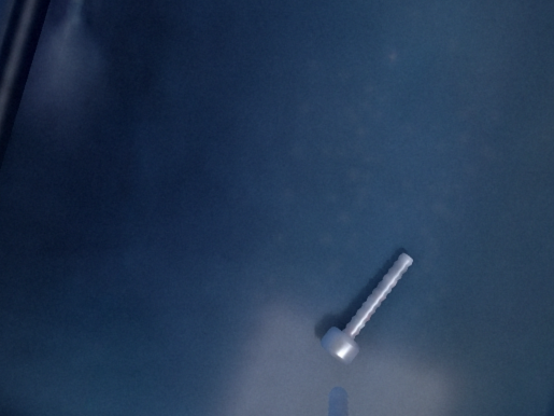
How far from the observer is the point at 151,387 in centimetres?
17.0

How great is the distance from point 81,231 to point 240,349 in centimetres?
4.3

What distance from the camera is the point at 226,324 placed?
17.0 cm

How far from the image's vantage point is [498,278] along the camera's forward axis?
17.6 centimetres

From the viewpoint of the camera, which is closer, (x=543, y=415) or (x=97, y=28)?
(x=97, y=28)

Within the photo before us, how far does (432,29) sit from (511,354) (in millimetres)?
76

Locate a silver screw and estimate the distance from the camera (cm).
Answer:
[344, 342], 16.5 cm

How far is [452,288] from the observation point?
0.175 metres

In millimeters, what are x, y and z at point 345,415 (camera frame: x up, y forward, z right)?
(-33, 124, 11)

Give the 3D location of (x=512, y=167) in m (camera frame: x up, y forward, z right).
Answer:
(0.009, 0.174, 0.053)

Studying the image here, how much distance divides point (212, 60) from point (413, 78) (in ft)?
0.144

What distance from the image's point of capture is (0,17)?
149mm

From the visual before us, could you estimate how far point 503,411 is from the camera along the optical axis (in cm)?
18.0

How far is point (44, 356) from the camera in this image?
0.166 meters

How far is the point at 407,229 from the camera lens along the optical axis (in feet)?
0.565

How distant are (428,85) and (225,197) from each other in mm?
51
